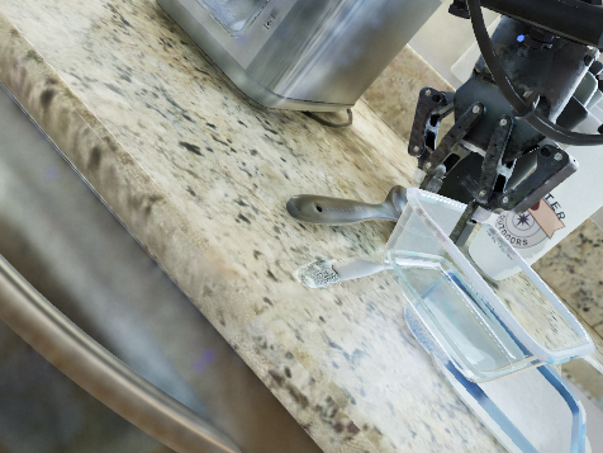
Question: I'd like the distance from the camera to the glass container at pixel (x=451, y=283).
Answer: From where the picture was taken, the glass container at pixel (x=451, y=283) is about 40 cm away.

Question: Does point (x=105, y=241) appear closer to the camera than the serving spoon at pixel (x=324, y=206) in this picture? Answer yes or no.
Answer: yes

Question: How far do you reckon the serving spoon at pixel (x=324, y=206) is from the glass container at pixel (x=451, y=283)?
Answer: The Euclidean distance from the serving spoon at pixel (x=324, y=206) to the glass container at pixel (x=451, y=283) measures 11 cm.

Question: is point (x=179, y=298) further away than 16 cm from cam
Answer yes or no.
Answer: yes

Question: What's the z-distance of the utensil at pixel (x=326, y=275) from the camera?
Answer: Looking through the camera, the utensil at pixel (x=326, y=275) is about 40 cm away.

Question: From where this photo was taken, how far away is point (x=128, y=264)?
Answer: The camera sees point (x=128, y=264) at a depth of 37 cm.

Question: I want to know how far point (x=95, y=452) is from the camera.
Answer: The camera is separated from point (x=95, y=452) by 42 cm.

